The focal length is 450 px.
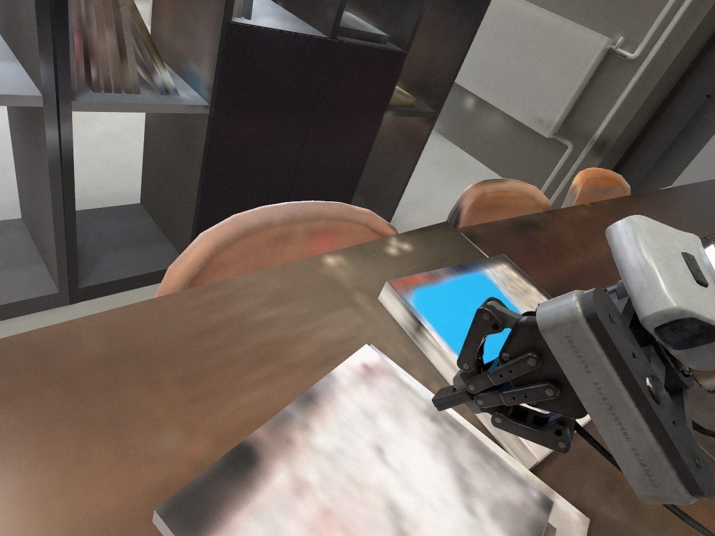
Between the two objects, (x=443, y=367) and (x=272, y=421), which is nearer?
(x=272, y=421)

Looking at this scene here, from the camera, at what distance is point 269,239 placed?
0.688 metres

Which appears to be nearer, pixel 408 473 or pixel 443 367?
pixel 408 473

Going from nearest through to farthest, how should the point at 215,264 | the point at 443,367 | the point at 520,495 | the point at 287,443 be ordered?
the point at 287,443 < the point at 520,495 < the point at 443,367 < the point at 215,264

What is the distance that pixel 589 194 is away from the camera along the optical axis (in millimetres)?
1546

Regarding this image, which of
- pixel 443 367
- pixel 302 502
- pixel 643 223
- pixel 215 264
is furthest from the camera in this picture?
pixel 215 264

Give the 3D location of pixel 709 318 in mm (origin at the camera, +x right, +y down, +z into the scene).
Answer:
(172, 25, 221)

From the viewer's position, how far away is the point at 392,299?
0.622 m

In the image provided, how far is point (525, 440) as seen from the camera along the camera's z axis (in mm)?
493

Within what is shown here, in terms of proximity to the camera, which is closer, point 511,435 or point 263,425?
point 263,425

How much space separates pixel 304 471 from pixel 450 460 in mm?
128

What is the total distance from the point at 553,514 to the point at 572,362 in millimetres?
297

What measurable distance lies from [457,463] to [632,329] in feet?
0.614

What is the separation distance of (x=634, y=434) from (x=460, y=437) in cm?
19.1

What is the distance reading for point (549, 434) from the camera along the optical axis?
0.339 m

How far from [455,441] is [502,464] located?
0.044m

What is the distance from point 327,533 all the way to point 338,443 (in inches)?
2.67

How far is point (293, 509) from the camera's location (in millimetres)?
308

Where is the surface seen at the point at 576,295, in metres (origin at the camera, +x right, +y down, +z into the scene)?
(0.115, 0.014, 0.238)

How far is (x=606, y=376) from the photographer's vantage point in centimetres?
23.1

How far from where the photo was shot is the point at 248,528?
29.0cm

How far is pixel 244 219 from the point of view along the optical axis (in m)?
0.627

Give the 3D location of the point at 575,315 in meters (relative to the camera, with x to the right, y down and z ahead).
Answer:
(0.111, 0.024, 0.232)
